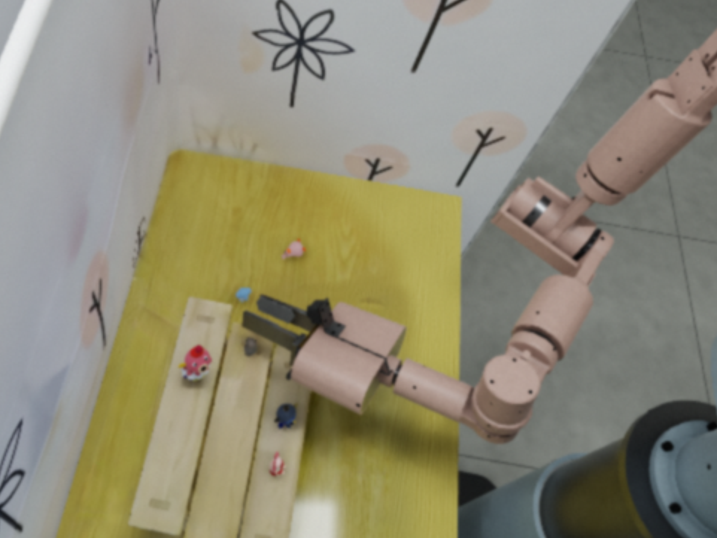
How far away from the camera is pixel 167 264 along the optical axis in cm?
109.7

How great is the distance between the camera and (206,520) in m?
0.838

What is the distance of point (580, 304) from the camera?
2.855 ft

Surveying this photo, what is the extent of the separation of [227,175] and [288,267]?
21.4 centimetres

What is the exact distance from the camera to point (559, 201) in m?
0.929

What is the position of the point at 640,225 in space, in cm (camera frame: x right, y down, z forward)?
(88.6, -14.3, 227.5)

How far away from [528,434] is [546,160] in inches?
36.89

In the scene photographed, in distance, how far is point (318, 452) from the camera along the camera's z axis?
3.310 ft

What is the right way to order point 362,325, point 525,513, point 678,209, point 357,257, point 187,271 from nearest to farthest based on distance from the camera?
point 362,325
point 525,513
point 187,271
point 357,257
point 678,209

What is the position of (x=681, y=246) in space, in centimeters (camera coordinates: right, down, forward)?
(100.5, -7.7, 226.6)

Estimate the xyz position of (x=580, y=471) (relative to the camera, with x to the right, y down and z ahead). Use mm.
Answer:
(268, 247, 889)

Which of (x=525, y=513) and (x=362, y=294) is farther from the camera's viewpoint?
(x=362, y=294)

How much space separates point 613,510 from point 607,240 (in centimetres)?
33.3

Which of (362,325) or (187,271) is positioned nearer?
(362,325)

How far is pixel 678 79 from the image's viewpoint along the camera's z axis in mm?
776

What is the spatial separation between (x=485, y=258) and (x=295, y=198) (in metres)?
1.034

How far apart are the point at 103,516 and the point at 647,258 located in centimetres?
183.6

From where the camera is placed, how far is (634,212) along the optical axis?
2297 millimetres

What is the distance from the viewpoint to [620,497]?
30.84 inches

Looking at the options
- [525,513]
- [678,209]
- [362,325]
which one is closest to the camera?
[362,325]

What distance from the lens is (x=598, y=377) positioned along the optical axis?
199.6 cm

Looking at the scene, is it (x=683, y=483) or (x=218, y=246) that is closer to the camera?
(x=683, y=483)

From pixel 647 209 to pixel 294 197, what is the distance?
1523mm
